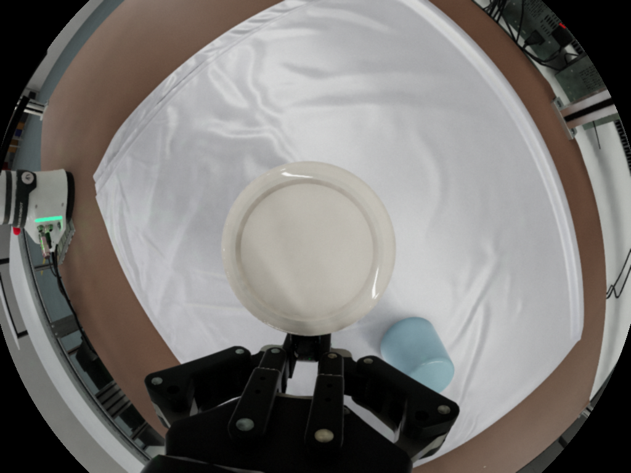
Question: Let me know the depth of the spot at (113, 189). Reply in plain English.
Answer: The spot at (113, 189) is at a depth of 27.7 cm.

Question: So how far is the spot at (113, 189) from the spot at (239, 351)? Reply in plain English.
Answer: The 3D distance between the spot at (113, 189) and the spot at (239, 351) comes to 38.7 cm.

Question: Between the spot at (179, 264) and the spot at (239, 351), which is further from where the shot was taken? Reply in plain English.
Answer: Of the pair the spot at (239, 351) and the spot at (179, 264), the one farther out is the spot at (179, 264).

Question: I want to know how far the spot at (274, 190) is from the camera. Reply in plain English.
Answer: In this image, the depth of the spot at (274, 190) is roughly 10.5 cm.

Question: Estimate depth: the spot at (319, 114). Reply in plain English.
Answer: The spot at (319, 114) lies at roughly 24.1 cm from the camera.

Question: Need depth of the spot at (541, 217) from the camera. Reply in plain English.
Answer: The spot at (541, 217) sits 22.1 cm from the camera.

Question: What depth would a depth sensor at the camera report for the spot at (215, 416)? Reply in plain English.
Answer: The depth of the spot at (215, 416) is 5.8 cm.

Question: Length of the straight line joining the spot at (215, 416) and the spot at (274, 190)? Reply in plain English.
Answer: The vector from the spot at (215, 416) to the spot at (274, 190) has a length of 10.1 cm.

